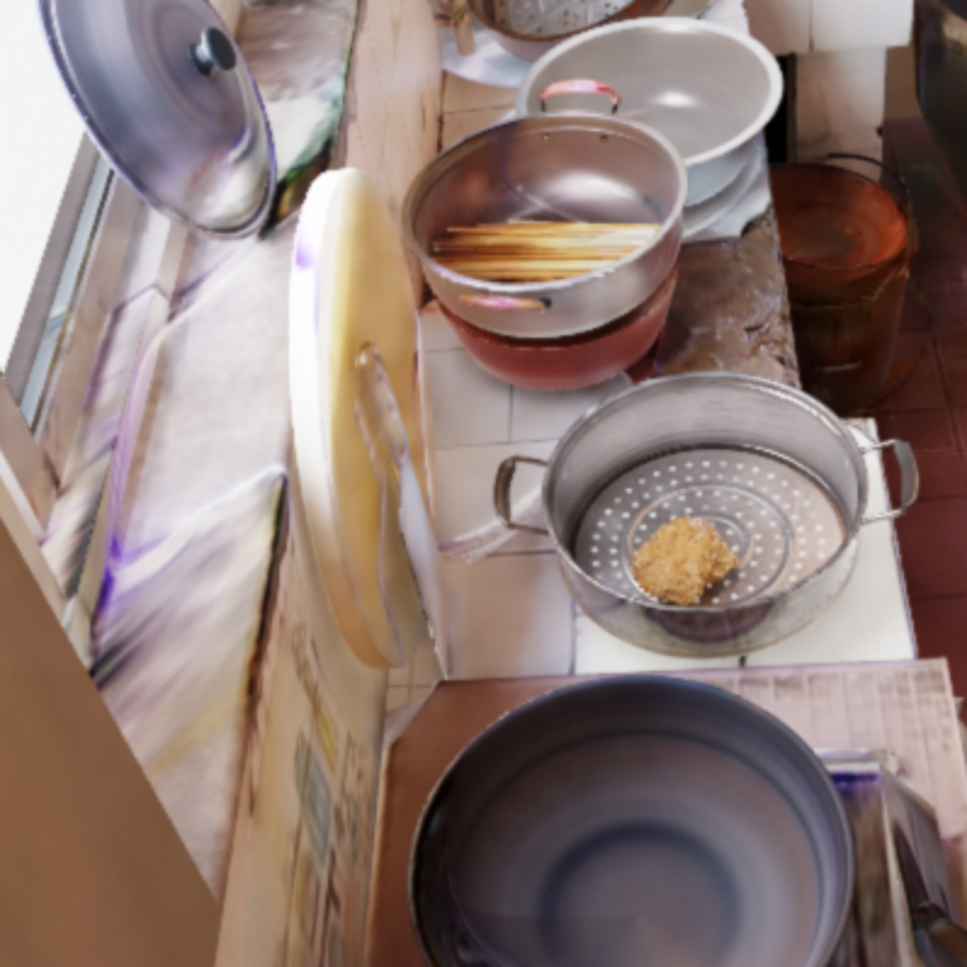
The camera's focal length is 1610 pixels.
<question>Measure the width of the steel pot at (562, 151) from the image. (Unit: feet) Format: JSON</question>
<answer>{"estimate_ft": 1.0}</answer>
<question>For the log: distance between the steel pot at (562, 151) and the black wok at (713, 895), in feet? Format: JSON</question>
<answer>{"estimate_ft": 3.0}</answer>
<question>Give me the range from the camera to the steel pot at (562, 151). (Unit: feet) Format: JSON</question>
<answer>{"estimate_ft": 5.8}</answer>
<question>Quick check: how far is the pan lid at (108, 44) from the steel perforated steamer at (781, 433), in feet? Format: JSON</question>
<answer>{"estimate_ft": 2.4}</answer>
